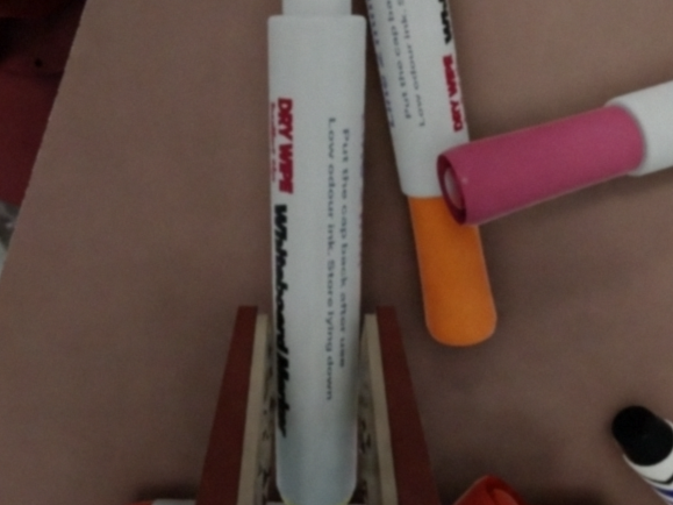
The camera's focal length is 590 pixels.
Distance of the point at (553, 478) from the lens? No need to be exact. 17 cm
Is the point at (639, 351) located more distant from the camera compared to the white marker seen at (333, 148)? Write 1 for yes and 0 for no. 1
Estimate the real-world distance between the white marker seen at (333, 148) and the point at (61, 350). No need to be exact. 10 cm
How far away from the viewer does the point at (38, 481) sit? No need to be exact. 17 cm
